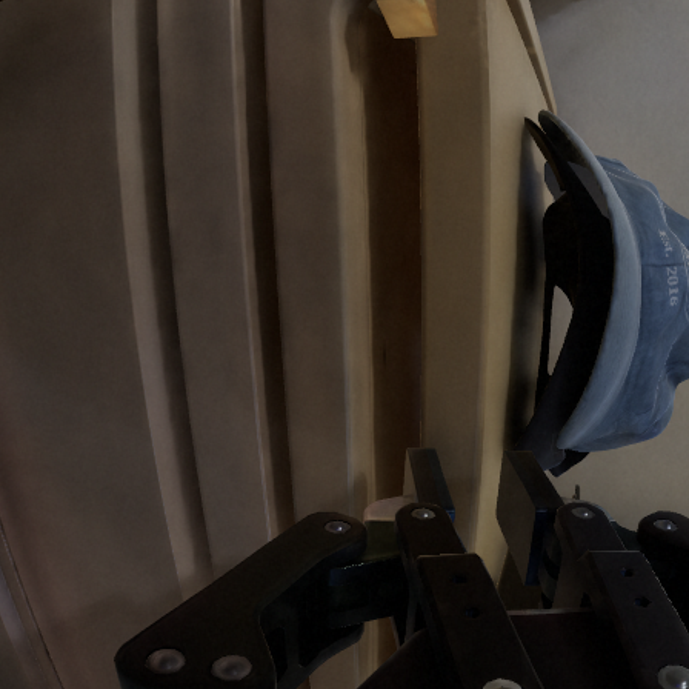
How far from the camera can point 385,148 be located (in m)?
0.193

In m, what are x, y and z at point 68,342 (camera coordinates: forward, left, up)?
(0.199, 0.096, 0.002)

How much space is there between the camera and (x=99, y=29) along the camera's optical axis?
0.162 meters

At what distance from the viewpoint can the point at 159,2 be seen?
153 mm

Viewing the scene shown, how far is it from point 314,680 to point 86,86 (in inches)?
8.65

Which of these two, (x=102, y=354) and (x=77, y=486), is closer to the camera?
(x=102, y=354)

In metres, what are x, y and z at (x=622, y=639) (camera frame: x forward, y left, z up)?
(0.075, -0.040, -0.041)

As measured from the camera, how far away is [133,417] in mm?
197

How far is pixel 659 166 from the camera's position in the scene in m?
0.602

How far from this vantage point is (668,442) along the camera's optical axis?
25.95 inches

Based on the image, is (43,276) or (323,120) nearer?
(323,120)

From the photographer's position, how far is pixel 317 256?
0.159 metres

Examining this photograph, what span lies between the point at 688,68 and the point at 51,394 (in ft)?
2.251

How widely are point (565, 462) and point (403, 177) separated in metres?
0.222

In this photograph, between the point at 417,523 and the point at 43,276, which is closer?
the point at 417,523

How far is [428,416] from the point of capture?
181 mm

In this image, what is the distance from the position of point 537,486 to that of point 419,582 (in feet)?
0.191
